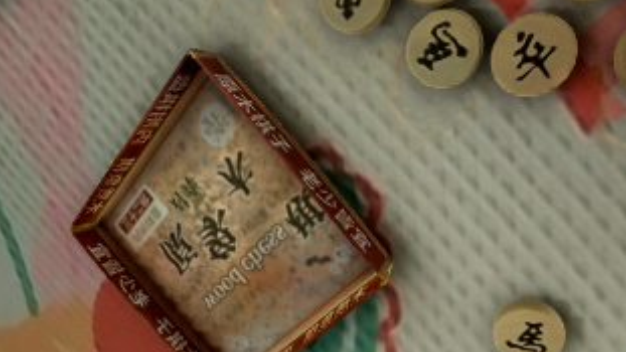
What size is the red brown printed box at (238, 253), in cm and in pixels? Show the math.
Actual span ≈ 13.0 cm
Endpoints: (134, 131), (313, 340)
Span in pixels = sqrt((313 - 134)^2 + (340 - 131)^2) = 275 px
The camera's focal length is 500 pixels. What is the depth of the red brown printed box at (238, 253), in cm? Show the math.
Distance from the camera = focal length * actual span / span in pixels = 500 * 13.0 / 275 = 23.6 cm
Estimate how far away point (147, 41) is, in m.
0.232
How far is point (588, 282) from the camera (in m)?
0.192
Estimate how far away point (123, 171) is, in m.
0.253
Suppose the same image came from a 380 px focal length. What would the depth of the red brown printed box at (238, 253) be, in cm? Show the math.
Distance from the camera = focal length * actual span / span in pixels = 380 * 13.0 / 275 = 18.0 cm
